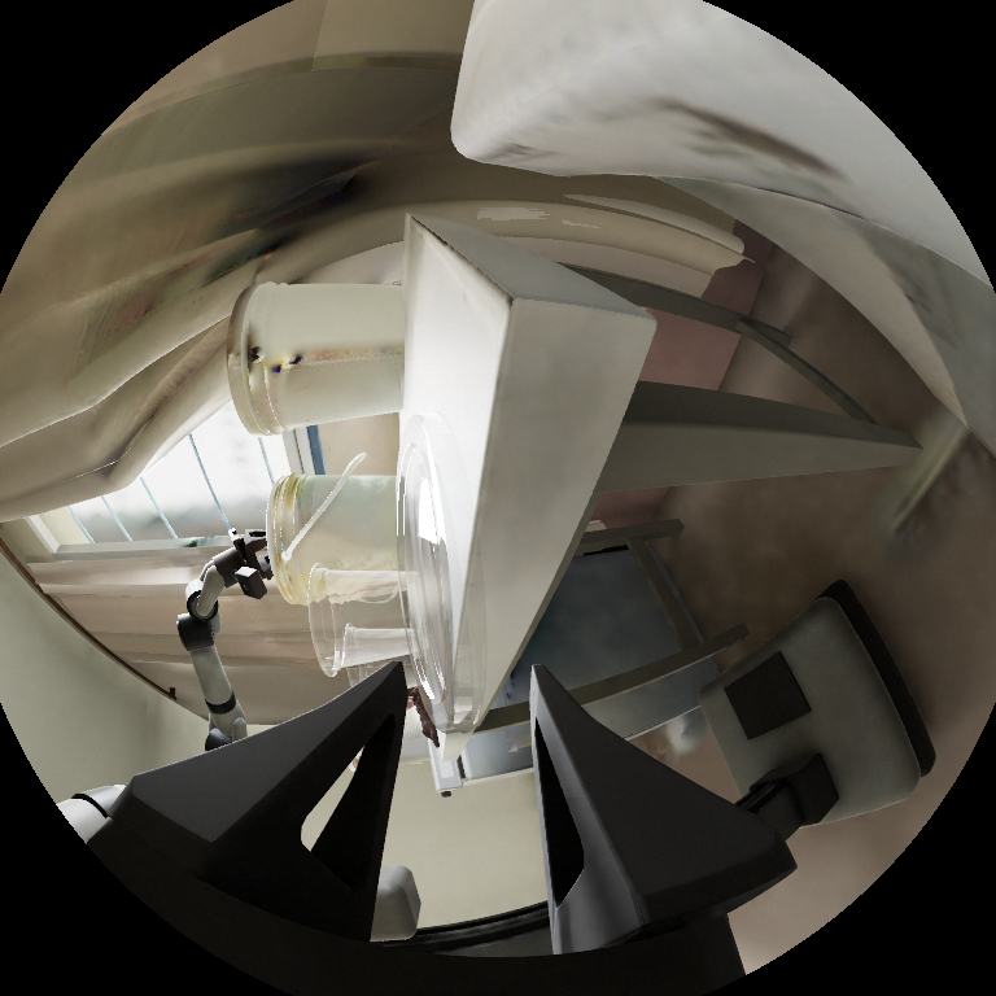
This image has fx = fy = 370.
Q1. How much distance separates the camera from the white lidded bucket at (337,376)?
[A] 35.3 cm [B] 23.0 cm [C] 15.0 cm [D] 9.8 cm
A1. [A] 35.3 cm

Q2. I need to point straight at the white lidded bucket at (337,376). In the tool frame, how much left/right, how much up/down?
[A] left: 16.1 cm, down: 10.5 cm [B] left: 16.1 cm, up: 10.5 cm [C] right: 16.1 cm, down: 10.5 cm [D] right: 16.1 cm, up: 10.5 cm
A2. [B] left: 16.1 cm, up: 10.5 cm

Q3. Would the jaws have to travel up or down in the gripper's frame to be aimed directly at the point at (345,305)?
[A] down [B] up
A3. [B] up

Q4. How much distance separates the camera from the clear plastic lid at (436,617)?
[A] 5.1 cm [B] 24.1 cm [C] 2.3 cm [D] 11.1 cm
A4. [D] 11.1 cm

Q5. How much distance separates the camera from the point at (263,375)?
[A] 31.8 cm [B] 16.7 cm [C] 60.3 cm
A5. [A] 31.8 cm

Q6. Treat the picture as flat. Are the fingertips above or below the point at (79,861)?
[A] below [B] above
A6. [B] above

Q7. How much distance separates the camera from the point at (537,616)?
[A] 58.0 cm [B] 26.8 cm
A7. [B] 26.8 cm

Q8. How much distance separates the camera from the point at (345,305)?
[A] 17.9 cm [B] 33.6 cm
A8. [B] 33.6 cm

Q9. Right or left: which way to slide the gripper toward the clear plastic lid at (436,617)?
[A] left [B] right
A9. [A] left

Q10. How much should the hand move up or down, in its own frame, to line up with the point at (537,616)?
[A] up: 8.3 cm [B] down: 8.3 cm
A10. [B] down: 8.3 cm

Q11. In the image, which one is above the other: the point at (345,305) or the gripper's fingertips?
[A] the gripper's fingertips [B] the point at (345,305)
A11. [B] the point at (345,305)

